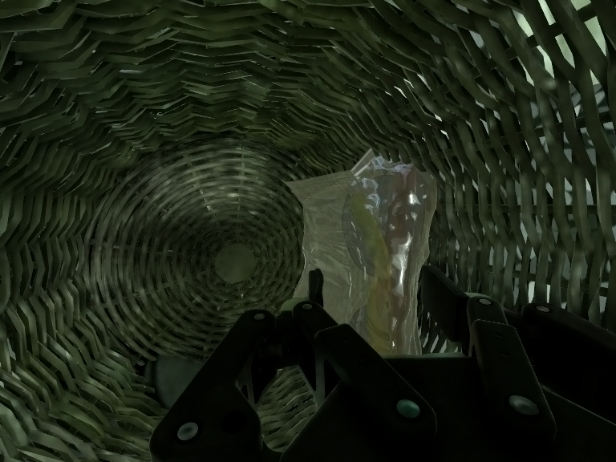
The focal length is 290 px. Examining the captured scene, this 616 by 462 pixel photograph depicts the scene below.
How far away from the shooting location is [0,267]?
12.1 cm

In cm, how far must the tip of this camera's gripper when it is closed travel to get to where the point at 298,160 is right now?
9.9

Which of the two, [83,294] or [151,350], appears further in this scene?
[151,350]

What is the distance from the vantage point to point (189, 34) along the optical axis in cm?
10.2

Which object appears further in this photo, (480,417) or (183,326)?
(183,326)

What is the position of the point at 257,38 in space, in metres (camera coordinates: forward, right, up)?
(0.106, -0.018, 0.069)

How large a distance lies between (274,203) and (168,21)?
127 mm

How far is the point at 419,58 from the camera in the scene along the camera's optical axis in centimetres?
9.8

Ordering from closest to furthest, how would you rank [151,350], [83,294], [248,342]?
1. [248,342]
2. [83,294]
3. [151,350]

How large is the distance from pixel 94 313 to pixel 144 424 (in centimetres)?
7.3

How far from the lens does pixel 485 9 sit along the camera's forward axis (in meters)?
0.078

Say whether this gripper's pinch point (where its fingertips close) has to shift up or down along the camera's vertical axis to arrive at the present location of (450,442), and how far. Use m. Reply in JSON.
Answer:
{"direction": "down", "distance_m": 0.017}

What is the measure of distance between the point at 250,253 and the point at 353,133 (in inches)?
4.19

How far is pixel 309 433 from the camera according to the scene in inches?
2.62

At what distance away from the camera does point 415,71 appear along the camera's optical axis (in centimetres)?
10.5

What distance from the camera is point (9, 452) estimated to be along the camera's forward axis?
0.370ft

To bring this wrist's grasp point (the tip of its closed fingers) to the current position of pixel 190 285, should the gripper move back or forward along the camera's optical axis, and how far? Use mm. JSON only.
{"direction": "forward", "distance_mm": 35}

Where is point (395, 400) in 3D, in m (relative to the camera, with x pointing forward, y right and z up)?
(0.066, 0.020, -0.038)

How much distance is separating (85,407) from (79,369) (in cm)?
2.1

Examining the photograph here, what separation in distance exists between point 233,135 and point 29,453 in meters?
0.184

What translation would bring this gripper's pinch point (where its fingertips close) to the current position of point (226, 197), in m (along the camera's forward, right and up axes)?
(0.035, -0.090, 0.051)

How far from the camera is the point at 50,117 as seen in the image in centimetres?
10.3

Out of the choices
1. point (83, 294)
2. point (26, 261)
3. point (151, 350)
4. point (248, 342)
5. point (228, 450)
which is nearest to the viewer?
point (228, 450)

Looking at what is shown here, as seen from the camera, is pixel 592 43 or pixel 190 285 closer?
pixel 592 43

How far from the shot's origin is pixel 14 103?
3.43 inches

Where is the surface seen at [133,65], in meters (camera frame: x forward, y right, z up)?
(0.103, -0.061, 0.058)

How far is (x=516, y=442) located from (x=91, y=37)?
0.149 m
